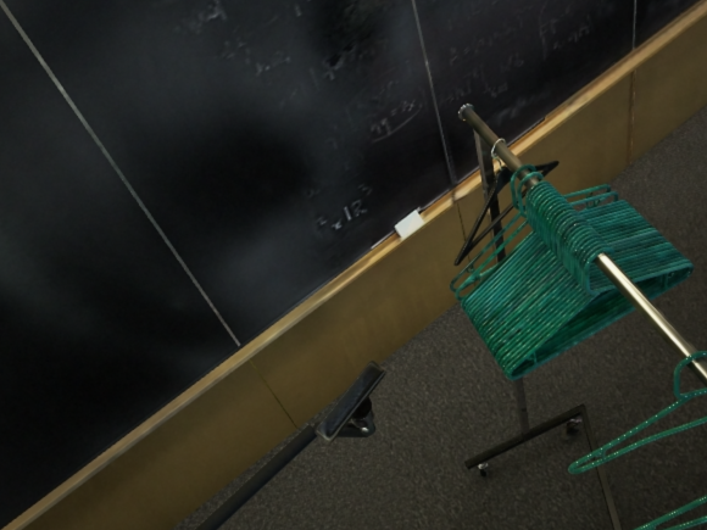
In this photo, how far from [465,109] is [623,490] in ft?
5.407

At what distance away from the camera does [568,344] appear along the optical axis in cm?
129.2

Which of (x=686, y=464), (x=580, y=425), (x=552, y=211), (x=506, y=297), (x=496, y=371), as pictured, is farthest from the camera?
(x=496, y=371)

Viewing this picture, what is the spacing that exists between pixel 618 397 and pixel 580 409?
0.817 feet

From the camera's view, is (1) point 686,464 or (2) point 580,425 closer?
(1) point 686,464

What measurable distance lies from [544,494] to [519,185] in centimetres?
159.6

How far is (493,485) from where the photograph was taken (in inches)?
100.57

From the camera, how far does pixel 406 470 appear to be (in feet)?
8.800

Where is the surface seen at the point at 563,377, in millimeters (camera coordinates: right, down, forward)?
(859, 458, 2765)

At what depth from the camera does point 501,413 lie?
2.733 m

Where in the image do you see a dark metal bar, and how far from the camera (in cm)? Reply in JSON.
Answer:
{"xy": [544, 428], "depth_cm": 248.7}

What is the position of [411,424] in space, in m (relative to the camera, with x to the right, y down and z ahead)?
(0.241, 0.663, 2.807)

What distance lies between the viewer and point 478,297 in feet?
4.491

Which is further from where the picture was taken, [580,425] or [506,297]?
[580,425]

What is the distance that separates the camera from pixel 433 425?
2.777 metres

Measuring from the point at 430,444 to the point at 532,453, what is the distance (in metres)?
0.396

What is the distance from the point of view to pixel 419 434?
9.083 ft

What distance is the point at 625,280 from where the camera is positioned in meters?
1.090
